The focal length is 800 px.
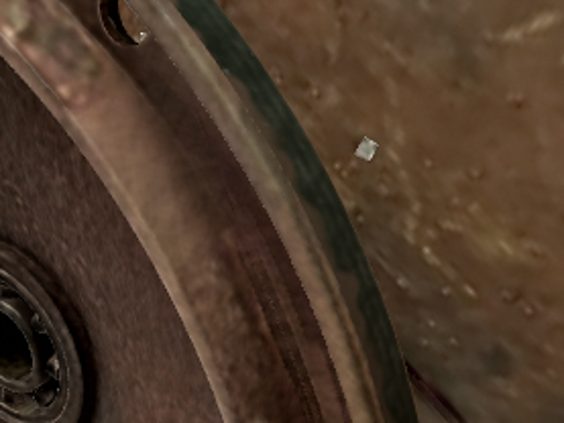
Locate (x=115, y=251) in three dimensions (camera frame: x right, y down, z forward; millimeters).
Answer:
(-27, 7, 135)

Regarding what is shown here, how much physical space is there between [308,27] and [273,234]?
0.233 ft

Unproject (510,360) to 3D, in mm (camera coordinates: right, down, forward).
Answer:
(45, 30, 155)

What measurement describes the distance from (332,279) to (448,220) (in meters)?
0.071

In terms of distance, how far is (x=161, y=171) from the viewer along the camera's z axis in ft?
0.316

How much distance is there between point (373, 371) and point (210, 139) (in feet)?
0.109

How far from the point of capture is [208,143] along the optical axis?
0.097m

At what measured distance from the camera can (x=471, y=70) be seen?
13.8 centimetres

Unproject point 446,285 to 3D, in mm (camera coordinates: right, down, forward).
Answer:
(33, 15, 157)

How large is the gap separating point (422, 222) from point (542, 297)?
0.027m

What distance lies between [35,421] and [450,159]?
0.101 meters

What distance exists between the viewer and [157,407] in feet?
0.474

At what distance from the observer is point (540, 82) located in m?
0.131

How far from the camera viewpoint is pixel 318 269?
8.5cm

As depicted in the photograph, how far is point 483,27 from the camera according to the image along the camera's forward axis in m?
0.134

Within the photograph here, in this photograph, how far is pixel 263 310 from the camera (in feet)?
0.324

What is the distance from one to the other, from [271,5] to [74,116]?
7.4cm

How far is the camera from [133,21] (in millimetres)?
182
